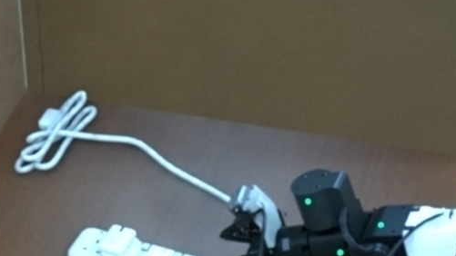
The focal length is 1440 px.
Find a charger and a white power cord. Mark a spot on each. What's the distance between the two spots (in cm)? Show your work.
Charger: pixel (117, 245), depth ≈ 216.3 cm
White power cord: pixel (54, 120), depth ≈ 248.1 cm
Gap across the image ≈ 25.2 cm
Depth gap = 248.1 − 216.3 = 31.8 cm
Distance = √(gap across the image² + depth gap²) = √(25.2² + 31.8²) = 40.6 cm
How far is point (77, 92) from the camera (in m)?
2.55
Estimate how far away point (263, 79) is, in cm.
242.2
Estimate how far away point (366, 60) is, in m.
2.34
